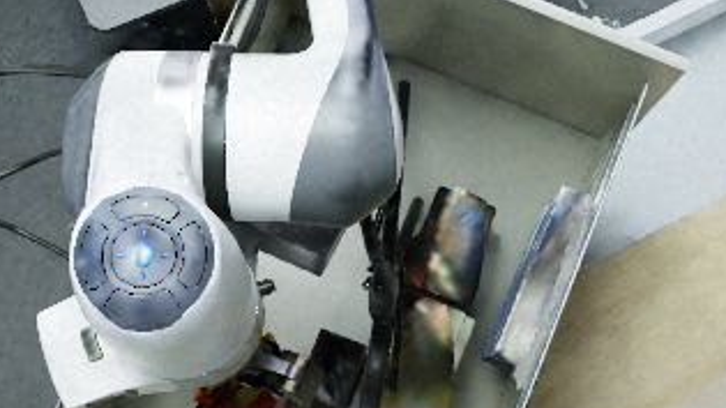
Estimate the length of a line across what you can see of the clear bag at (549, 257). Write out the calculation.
Real span: about 15.9 cm
Opposite edges: (505, 368), (577, 191)
Span in the image = sqrt((577 - 505)^2 + (368 - 191)^2) = 191 px
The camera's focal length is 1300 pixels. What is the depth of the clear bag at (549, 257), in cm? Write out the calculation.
Depth = focal length * real span / span in the image = 1300 * 15.9 / 191 = 108.2 cm
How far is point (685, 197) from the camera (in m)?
1.532
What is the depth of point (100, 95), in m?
0.697
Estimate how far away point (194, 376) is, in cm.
75.4
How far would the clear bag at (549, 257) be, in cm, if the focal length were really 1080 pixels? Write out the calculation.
Depth = focal length * real span / span in the image = 1080 * 15.9 / 191 = 89.9 cm
